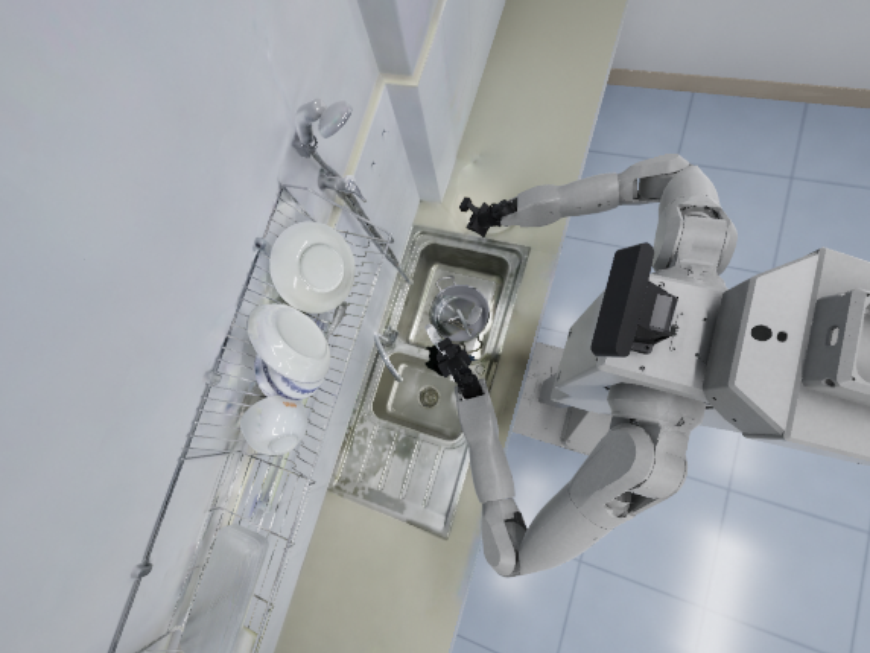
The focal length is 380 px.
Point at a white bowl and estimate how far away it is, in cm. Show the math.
Pixel: (280, 425)
Edges: (273, 396), (273, 454)
Size in pixels = 454 − 396 = 58 px
Physical size ≈ 12.1 cm
Depth = focal length × physical size / size in pixels = 380 × 12.1 / 58 = 79.3 cm
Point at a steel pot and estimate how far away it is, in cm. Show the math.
Pixel: (440, 306)
Edges: (432, 299), (484, 327)
Size in pixels = √((484 − 432)² + (327 − 299)²) = 59 px
Physical size ≈ 26.6 cm
Depth = focal length × physical size / size in pixels = 380 × 26.6 / 59 = 171.3 cm
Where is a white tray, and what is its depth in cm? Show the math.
Pixel: (233, 588)
Edges: (198, 588), (249, 606)
Size in pixels = √((249 − 198)² + (606 − 588)²) = 54 px
Physical size ≈ 12.1 cm
Depth = focal length × physical size / size in pixels = 380 × 12.1 / 54 = 85.1 cm
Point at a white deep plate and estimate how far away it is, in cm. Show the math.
Pixel: (279, 340)
Edges: (254, 307), (324, 377)
Size in pixels = √((324 − 254)² + (377 − 307)²) = 99 px
Physical size ≈ 20.1 cm
Depth = focal length × physical size / size in pixels = 380 × 20.1 / 99 = 77.2 cm
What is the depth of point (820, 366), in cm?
47.6
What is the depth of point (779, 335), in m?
0.709
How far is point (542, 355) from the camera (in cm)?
200.5
